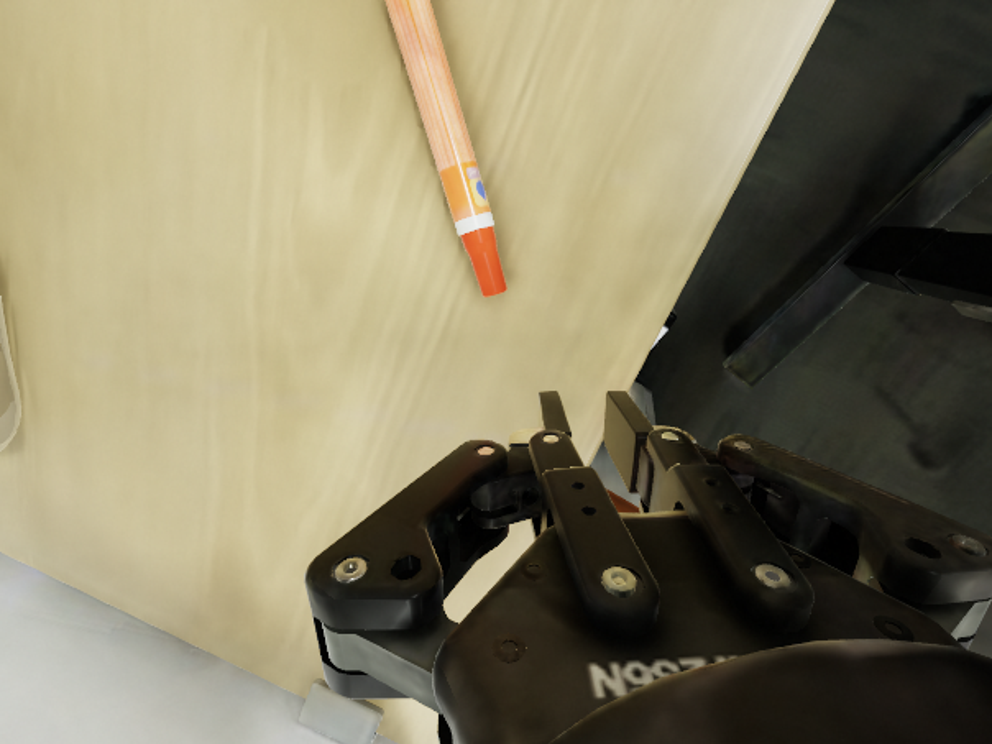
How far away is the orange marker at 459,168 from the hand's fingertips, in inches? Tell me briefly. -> I estimate 4.2 inches.
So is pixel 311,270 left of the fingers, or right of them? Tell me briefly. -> Pretty sure it's left.
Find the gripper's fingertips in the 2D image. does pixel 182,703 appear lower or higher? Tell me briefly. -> In the 2D image, pixel 182,703 appears lower than the gripper's fingertips.
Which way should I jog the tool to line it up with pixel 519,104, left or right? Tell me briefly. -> Pixel 519,104? left.
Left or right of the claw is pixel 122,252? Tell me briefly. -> Easy: left.
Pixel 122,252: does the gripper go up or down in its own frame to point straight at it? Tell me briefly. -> Move up.
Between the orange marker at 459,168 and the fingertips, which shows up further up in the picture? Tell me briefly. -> In the picture, the orange marker at 459,168 appears further up.
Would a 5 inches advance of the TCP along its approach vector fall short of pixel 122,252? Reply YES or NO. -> NO
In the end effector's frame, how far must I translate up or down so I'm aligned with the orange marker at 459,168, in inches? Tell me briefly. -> You'd move 3.5 inches up.
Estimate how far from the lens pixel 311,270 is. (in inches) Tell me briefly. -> It's 8.8 inches away.
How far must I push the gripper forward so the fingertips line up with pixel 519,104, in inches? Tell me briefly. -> I'd say 2.1 inches.
